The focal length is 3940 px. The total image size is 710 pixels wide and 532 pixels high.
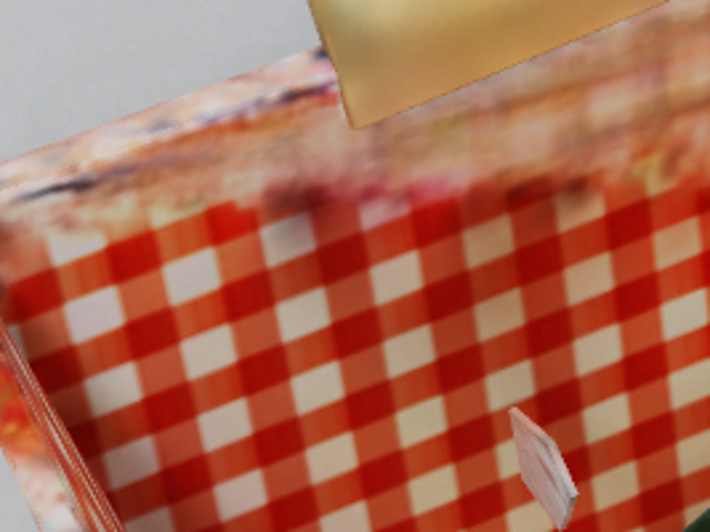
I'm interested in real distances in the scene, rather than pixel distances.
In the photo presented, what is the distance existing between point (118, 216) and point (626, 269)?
0.067 meters

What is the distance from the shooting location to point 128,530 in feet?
1.481

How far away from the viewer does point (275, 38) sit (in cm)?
54.9

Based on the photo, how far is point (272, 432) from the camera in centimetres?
45.1

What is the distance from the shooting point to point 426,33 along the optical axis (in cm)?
42.3

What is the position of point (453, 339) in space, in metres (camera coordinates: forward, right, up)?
(0.453, 0.011, -0.008)

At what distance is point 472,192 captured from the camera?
0.440 meters

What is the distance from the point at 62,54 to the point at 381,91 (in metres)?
0.133

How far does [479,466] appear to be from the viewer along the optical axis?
1.536 ft

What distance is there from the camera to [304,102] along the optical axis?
42.2 cm

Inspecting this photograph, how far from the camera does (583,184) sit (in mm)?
446

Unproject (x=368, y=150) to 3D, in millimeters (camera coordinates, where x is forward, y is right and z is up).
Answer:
(430, 1, 13)

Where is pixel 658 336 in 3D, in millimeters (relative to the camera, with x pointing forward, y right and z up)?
(467, 36, -8)

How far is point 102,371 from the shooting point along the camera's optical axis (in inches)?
17.11
